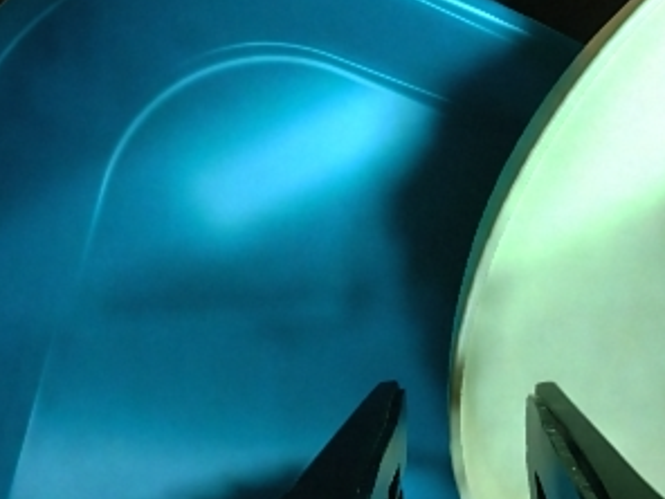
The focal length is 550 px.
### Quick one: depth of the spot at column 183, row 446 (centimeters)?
11.9 centimeters

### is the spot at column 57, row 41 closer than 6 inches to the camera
Yes

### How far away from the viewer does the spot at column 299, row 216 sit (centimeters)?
11.0 centimeters

